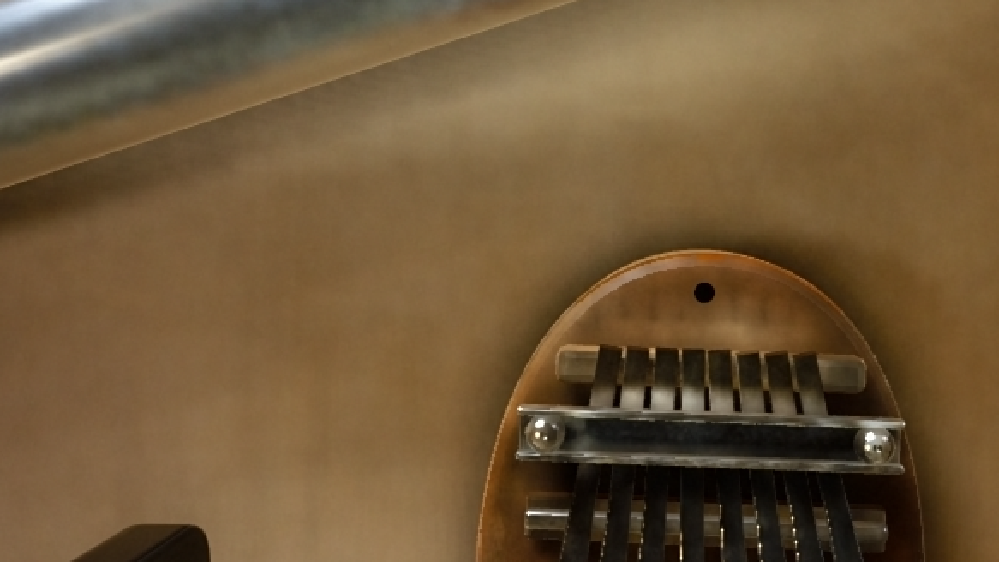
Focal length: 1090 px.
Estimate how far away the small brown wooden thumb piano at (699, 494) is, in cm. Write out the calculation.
Physical size ≈ 4.9 cm
Edge pixels: (483, 494), (918, 494)
Size in pixels = 918 − 483 = 435 px
Depth = focal length × physical size / size in pixels = 1090 × 4.9 / 435 = 12.3 cm
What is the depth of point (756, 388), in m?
0.118
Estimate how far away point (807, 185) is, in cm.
13.9
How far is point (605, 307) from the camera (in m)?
0.122
